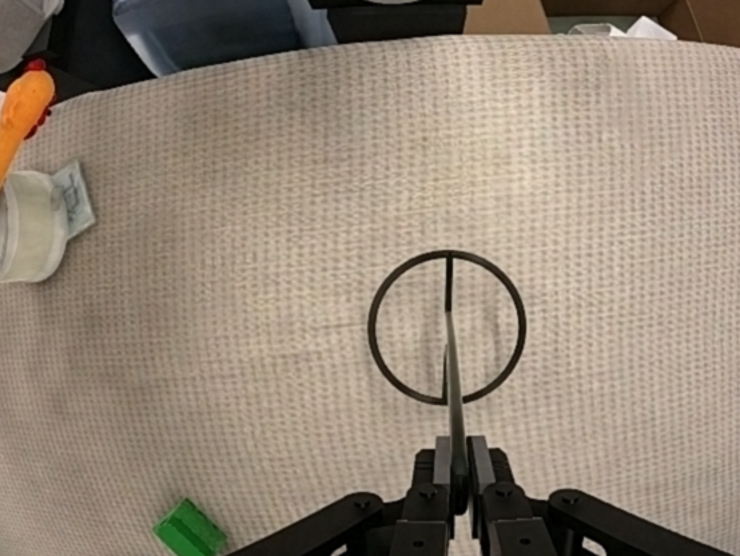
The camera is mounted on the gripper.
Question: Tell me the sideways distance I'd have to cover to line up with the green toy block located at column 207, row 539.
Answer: I'd say 26.0 cm to the left.

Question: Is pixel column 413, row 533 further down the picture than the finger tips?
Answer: Yes.

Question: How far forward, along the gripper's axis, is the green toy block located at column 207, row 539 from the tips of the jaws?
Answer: 23.3 cm more.

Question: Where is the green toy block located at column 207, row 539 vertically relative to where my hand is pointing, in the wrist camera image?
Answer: Moving 25.0 cm down aligns it.

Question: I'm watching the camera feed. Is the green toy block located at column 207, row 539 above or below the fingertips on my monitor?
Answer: In the picture, the green toy block located at column 207, row 539 is below the fingertips.

